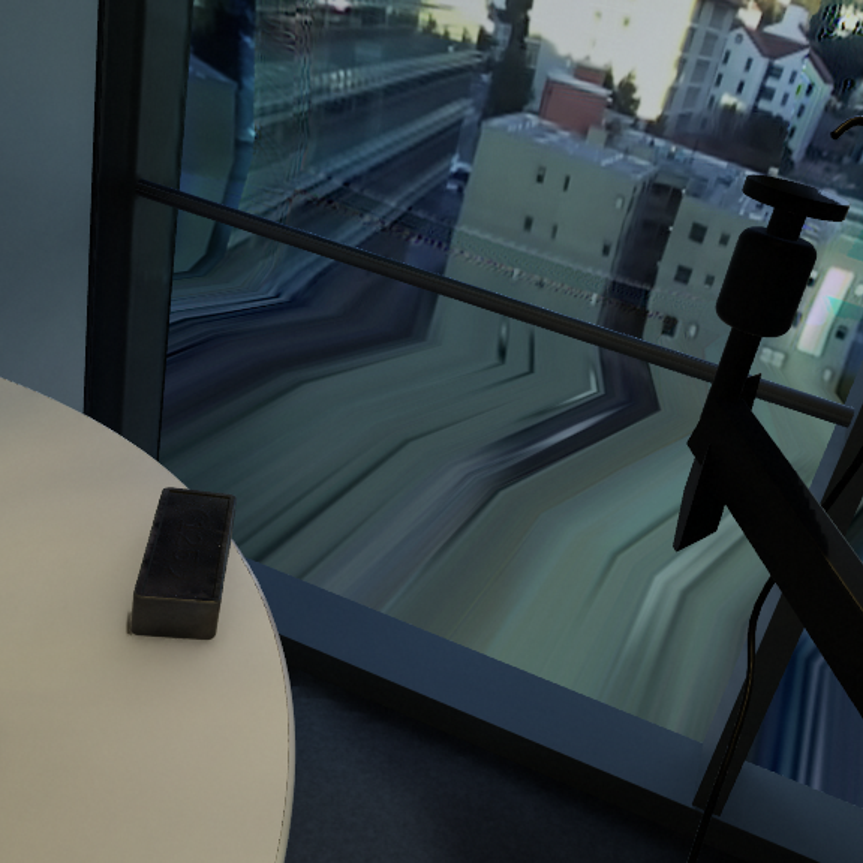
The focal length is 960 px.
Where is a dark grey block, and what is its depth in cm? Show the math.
Position in the image: (165, 588)
Opposite edges: (142, 558), (225, 571)
Size in the image = √((225 − 142)² + (571 − 558)²) = 84 px
True size ≈ 5.1 cm
Depth = focal length × true size / size in the image = 960 × 5.1 / 84 = 58.3 cm
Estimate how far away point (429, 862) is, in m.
1.795
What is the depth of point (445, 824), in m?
1.882
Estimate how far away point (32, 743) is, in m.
0.481
